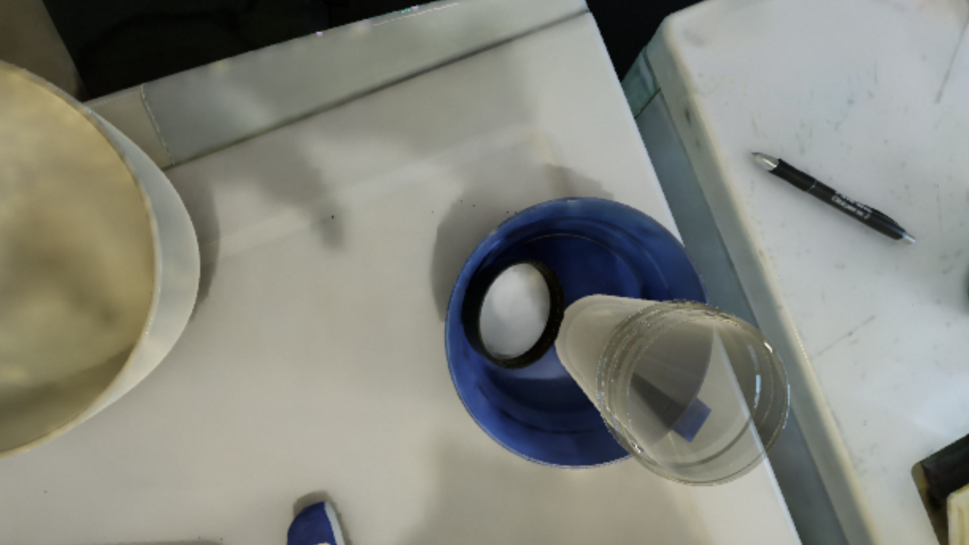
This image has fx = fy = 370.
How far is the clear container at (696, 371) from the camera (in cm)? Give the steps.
True size ≈ 8.9 cm
Edges: (556, 350), (785, 422)
Apparent size = √((785 − 556)² + (422 − 350)²) = 240 px
Depth = focal length × true size / apparent size = 370 × 8.9 / 240 = 13.7 cm
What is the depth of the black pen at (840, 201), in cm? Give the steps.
True size ≈ 14.9 cm
Edges: (751, 152), (914, 241)
Apparent size = √((914 − 751)² + (241 − 152)²) = 186 px
Depth = focal length × true size / apparent size = 370 × 14.9 / 186 = 29.6 cm
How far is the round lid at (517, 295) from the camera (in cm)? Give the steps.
True size ≈ 4.8 cm
Edges: (495, 363), (530, 259)
Apparent size = √((530 − 495)² + (363 − 259)²) = 110 px
Depth = focal length × true size / apparent size = 370 × 4.8 / 110 = 16.1 cm
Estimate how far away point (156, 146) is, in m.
0.177
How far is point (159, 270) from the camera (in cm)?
13.1
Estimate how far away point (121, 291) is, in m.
0.171
